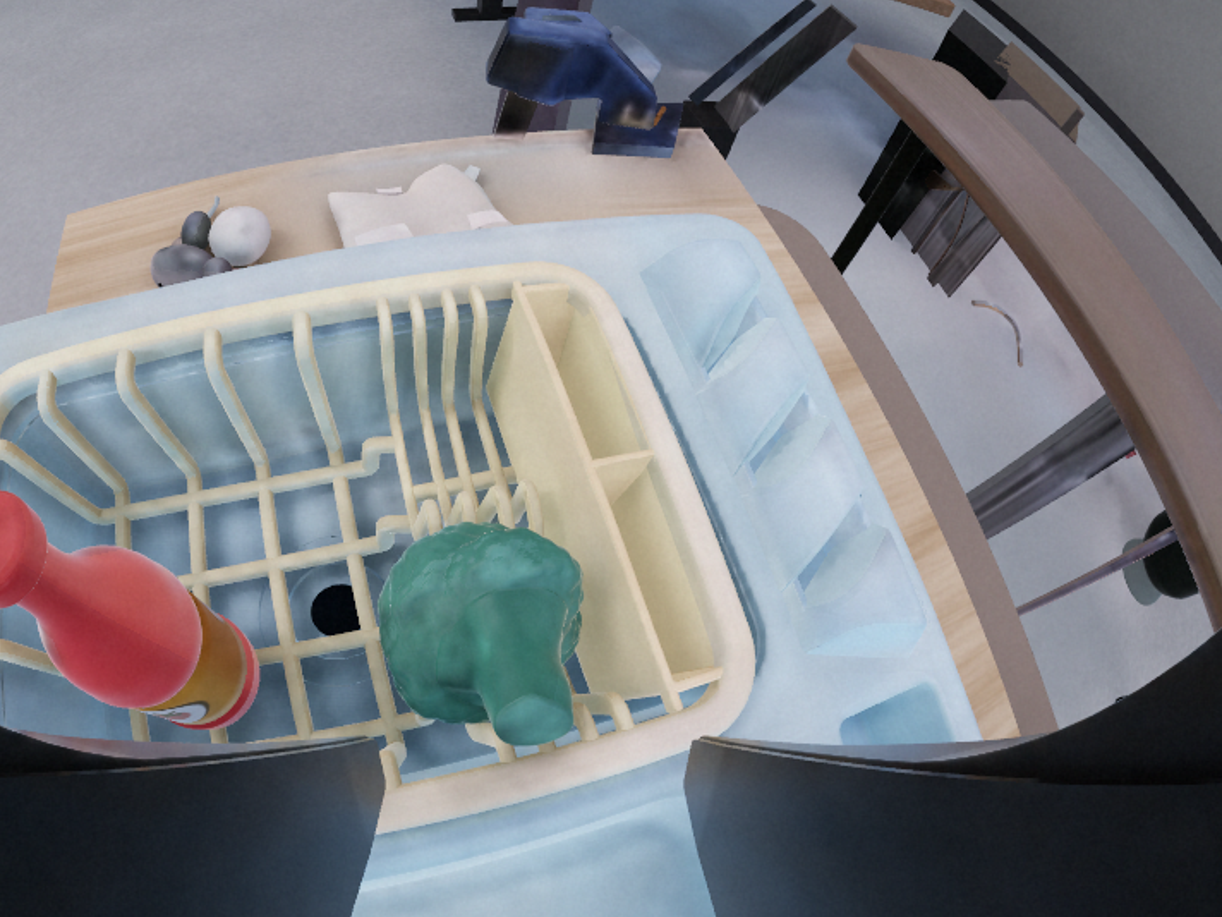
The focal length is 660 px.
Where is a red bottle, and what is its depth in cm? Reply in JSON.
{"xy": [7, 553], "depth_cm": 6.9}
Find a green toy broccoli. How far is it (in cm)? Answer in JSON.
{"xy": [460, 655], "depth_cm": 12.7}
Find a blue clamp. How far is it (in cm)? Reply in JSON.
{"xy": [553, 42], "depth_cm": 28.6}
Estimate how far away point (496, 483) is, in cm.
18.9
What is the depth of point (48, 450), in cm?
15.6
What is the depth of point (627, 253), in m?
0.197
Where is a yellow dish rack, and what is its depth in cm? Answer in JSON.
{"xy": [587, 491], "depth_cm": 15.2}
